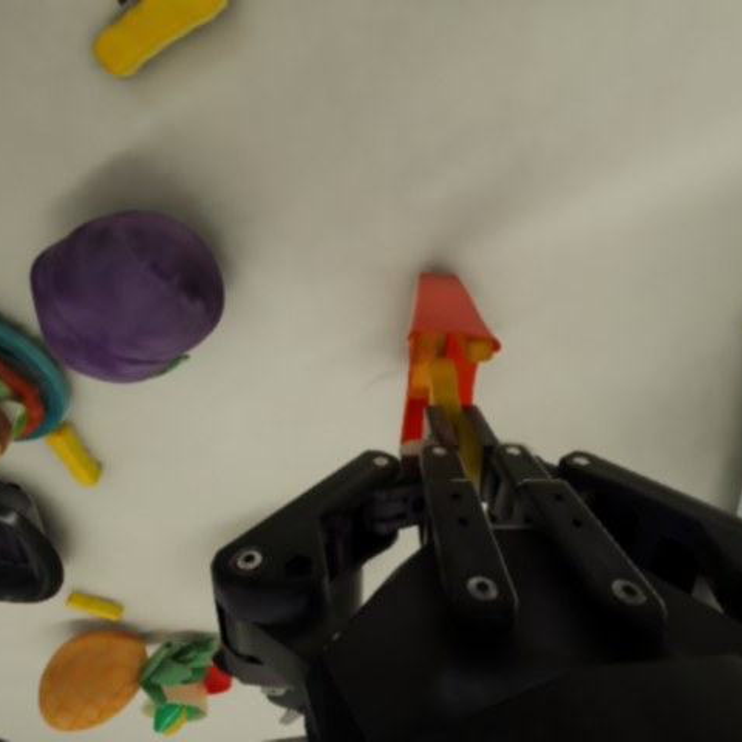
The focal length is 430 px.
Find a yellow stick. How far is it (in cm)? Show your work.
Position in the image: (96, 606)
Edge pixels: (68, 597), (121, 614)
Size in pixels = √((121 − 68)² + (614 − 597)²) = 56 px
True size ≈ 5.2 cm
Depth = focal length × true size ÷ size in pixels = 430 × 5.2 ÷ 56 = 39.9 cm
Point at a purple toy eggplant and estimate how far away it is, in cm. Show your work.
Position in the image: (105, 330)
Edge pixels: (40, 326), (217, 267)
Size in pixels = √((217 − 40)² + (326 − 267)²) = 187 px
True size ≈ 7.3 cm
Depth = focal length × true size ÷ size in pixels = 430 × 7.3 ÷ 187 = 16.8 cm
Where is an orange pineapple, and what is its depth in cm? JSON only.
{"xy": [76, 680], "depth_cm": 42.3}
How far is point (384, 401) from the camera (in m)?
0.273
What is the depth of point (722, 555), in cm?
9.0
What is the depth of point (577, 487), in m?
0.122
